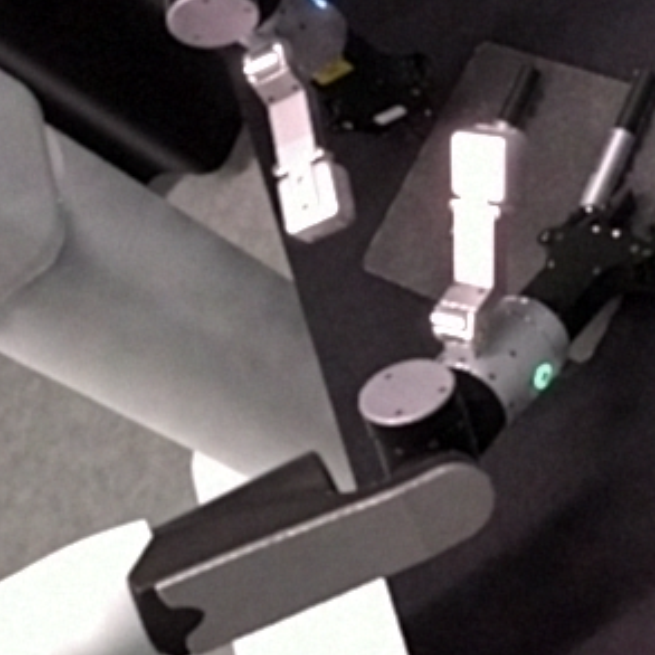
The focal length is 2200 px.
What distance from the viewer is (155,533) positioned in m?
1.31

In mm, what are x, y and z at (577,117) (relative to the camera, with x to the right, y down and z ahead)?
(178, -150, 1562)

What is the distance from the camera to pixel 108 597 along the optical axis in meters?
1.28

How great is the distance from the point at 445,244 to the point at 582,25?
18.8 centimetres

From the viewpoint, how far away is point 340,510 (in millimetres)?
1272

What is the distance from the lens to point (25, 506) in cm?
290.6

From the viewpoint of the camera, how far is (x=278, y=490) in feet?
4.26

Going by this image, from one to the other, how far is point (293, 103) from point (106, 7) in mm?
1233

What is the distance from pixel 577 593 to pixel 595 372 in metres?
0.15

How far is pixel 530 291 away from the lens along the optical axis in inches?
55.78

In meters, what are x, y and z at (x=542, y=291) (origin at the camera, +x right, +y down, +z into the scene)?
(0.138, -0.023, 1.413)

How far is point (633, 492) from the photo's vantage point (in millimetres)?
1413

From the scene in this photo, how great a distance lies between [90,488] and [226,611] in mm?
1571

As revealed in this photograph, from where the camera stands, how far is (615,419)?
1444mm

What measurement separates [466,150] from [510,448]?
0.25 metres

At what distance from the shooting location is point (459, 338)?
1338 mm

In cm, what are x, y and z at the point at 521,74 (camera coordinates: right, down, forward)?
(14.0, -18.2, 158.5)

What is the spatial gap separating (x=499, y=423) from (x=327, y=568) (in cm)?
14.5
